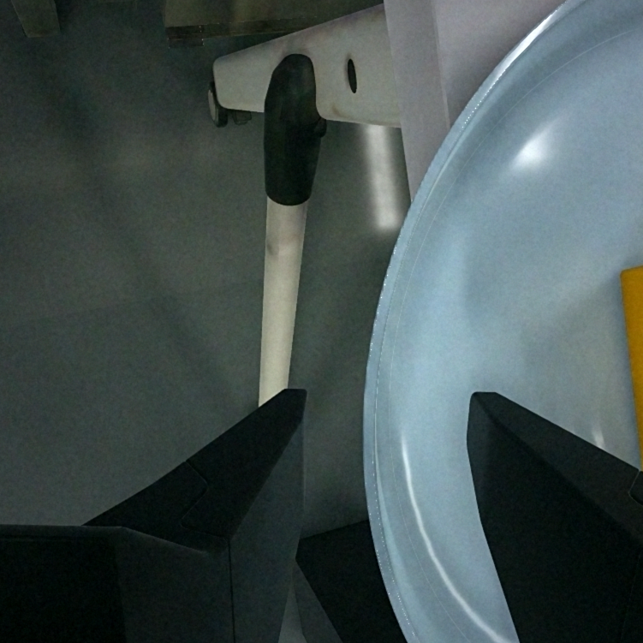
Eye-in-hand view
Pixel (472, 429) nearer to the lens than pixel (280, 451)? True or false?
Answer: False.
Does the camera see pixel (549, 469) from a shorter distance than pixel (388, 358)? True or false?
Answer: True.
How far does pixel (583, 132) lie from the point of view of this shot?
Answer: 136mm.
